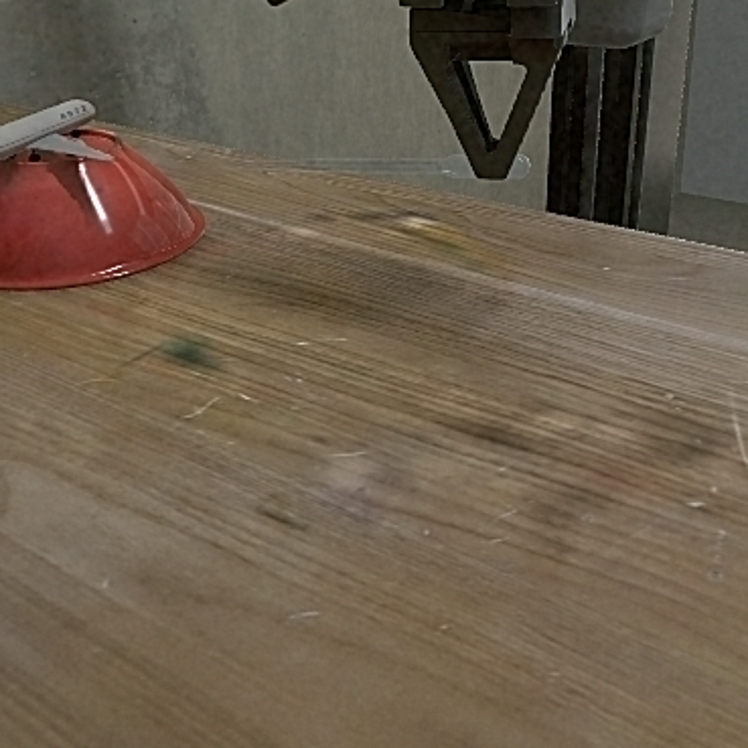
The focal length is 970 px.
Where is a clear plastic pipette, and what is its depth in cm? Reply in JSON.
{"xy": [410, 167], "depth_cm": 48.0}
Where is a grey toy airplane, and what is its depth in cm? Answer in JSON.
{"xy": [45, 134], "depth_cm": 55.3}
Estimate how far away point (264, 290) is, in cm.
51.9
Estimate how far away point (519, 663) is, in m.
0.277
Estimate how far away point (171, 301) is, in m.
0.511
